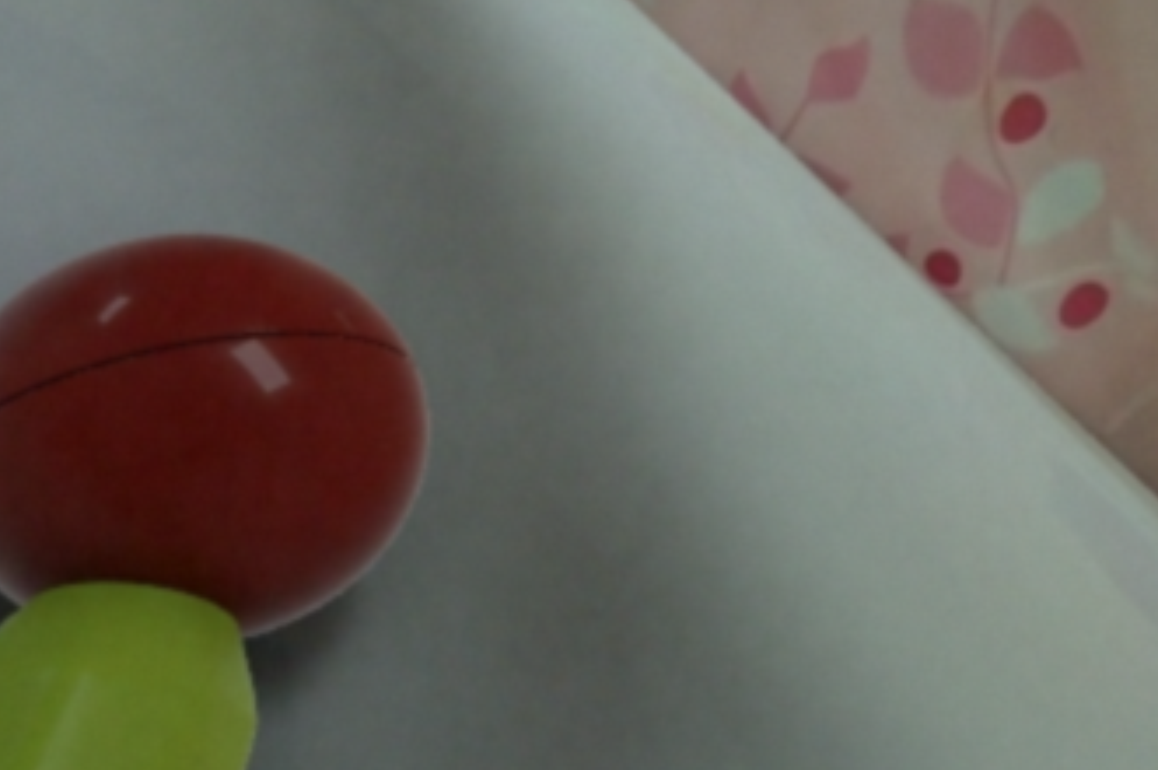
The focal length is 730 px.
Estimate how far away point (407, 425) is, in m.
0.06
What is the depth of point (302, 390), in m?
0.05
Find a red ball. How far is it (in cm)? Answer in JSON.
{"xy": [183, 456], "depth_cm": 4.8}
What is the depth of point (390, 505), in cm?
6.1
